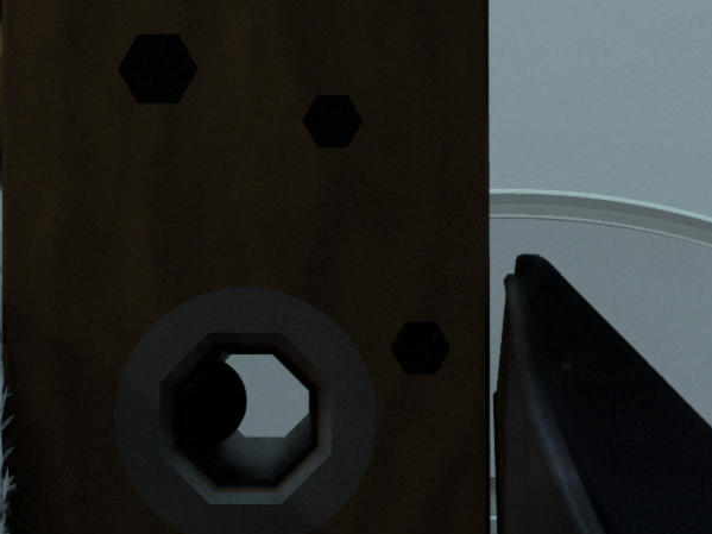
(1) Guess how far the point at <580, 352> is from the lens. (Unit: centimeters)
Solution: 7.6 centimeters
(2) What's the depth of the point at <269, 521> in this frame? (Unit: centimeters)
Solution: 8.4 centimeters
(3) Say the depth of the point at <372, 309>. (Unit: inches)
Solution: 3.3 inches
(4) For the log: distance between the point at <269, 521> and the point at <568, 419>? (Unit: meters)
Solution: 0.021 meters
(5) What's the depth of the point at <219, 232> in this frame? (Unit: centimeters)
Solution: 8.4 centimeters
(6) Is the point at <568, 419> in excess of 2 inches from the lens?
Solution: Yes
